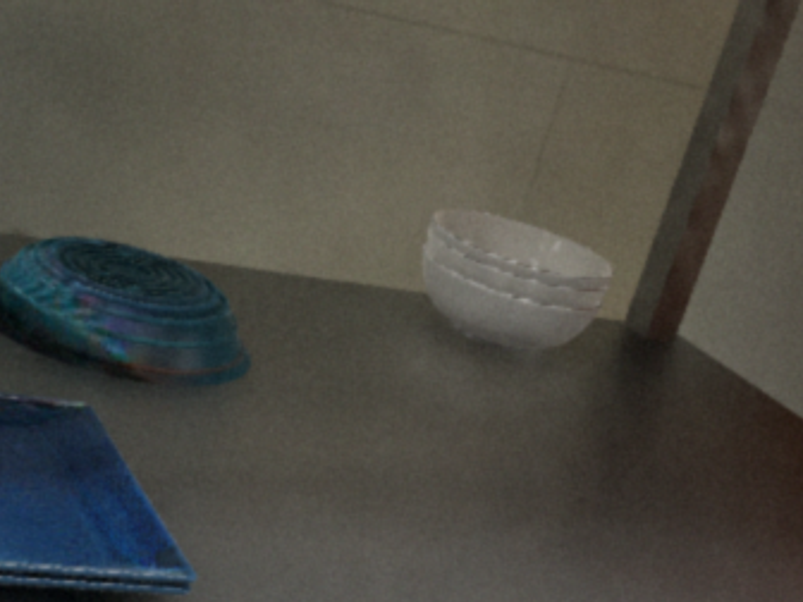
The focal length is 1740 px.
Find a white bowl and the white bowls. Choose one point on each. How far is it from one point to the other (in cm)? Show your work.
White bowl: at (481, 235), depth: about 145.0 cm
White bowls: at (495, 295), depth: about 132.9 cm
Difference in the image plane: about 6.1 cm
Depth difference = 145.0 - 132.9 = 12.1 cm
Distance = sqrt(difference in the image plane^2 + depth difference^2) = sqrt(6.1^2 + 12.1^2) = 13.6 cm
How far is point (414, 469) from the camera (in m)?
1.08
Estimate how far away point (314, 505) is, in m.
0.99
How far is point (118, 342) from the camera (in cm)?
109.2
